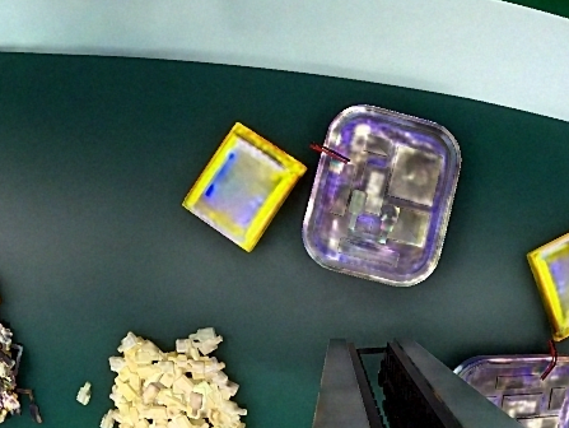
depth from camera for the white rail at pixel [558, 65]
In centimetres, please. 13.7
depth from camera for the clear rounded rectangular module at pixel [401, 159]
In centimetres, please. 13.4
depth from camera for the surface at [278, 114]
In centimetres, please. 14.6
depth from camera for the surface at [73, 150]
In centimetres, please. 15.3
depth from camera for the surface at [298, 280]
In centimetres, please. 14.3
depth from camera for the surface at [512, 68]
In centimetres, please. 13.9
